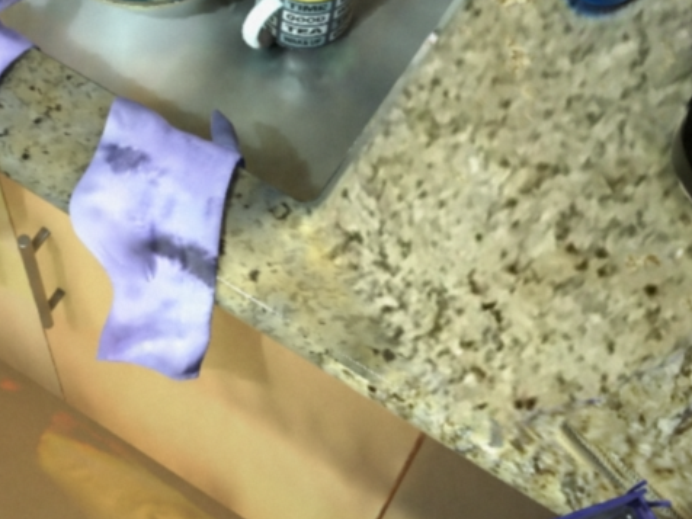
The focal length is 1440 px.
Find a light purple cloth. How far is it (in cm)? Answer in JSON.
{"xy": [172, 188], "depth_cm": 102.6}
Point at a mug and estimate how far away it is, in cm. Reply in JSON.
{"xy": [310, 22], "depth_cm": 119.4}
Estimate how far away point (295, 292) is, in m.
1.008
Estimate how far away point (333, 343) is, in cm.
99.3
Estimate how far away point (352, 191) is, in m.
1.037
